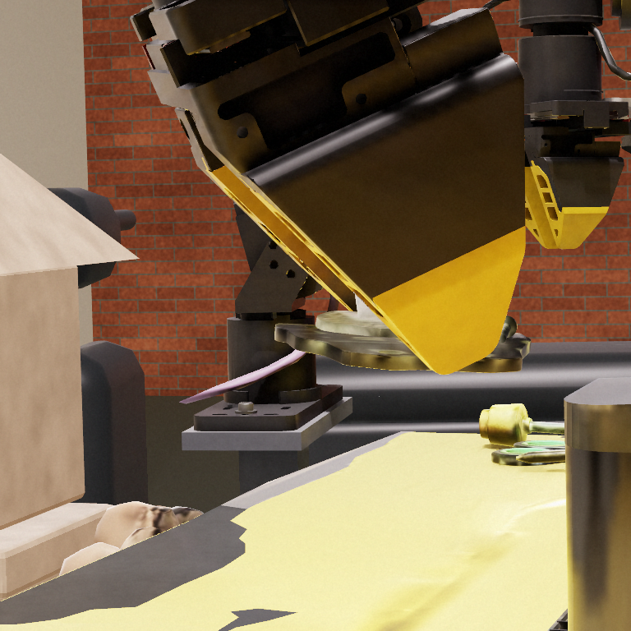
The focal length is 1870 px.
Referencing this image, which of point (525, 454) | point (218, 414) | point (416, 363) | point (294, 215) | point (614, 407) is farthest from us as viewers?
point (218, 414)

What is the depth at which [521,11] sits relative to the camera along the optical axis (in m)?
1.278

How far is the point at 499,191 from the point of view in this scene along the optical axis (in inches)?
15.25

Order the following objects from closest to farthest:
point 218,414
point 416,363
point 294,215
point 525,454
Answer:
point 294,215 → point 416,363 → point 525,454 → point 218,414

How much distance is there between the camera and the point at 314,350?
17.05 inches

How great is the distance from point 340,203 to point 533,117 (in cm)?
90.5

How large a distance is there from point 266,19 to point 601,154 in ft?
3.011

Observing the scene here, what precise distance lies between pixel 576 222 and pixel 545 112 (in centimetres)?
7.7

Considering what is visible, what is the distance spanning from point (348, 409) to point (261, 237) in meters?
0.183

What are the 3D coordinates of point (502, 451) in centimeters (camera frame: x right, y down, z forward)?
(11.4, 8.3, 114.5)

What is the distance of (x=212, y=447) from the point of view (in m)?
1.225

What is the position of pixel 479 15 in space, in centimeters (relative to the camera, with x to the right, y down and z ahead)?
(3.4, -6.2, 38.5)

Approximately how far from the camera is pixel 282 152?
38.3 cm

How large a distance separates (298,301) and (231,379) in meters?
0.073

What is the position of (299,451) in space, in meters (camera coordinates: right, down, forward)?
(-0.011, 0.095, 1.308)

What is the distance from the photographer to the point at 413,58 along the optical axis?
1.259 ft

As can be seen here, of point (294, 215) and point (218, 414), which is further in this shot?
point (218, 414)

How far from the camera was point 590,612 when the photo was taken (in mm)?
525

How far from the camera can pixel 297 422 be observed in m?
1.228

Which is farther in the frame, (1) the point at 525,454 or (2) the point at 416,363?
(1) the point at 525,454

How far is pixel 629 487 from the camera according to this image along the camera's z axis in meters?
0.514

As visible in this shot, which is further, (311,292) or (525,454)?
(311,292)

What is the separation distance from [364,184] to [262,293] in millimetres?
898
